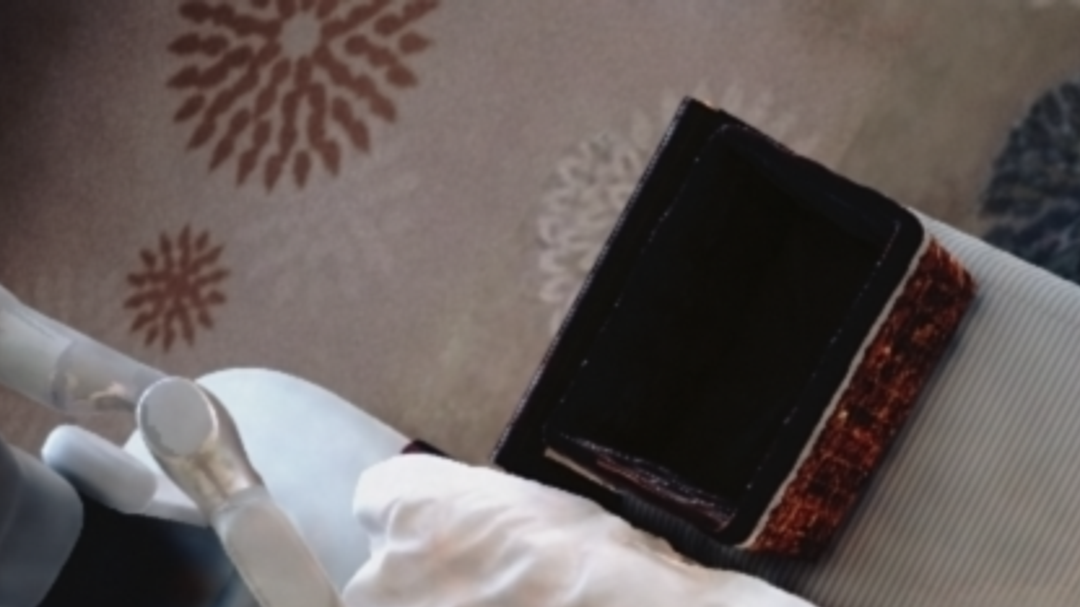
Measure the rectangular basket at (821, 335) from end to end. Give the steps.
True span ~ 42.4 cm
Opposite edges: (672, 517), (859, 184)
Span in the image = sqrt((859 - 672)**2 + (517 - 184)**2) = 382 px
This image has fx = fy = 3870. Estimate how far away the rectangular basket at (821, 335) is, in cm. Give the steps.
Depth = focal length * true span / span in the image = 3870 * 42.4 / 382 = 429.5 cm
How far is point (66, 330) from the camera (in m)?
4.228
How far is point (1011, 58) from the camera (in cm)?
498.7
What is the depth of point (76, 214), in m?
5.787
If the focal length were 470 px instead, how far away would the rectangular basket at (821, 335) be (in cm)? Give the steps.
Depth = focal length * true span / span in the image = 470 * 42.4 / 382 = 52.2 cm
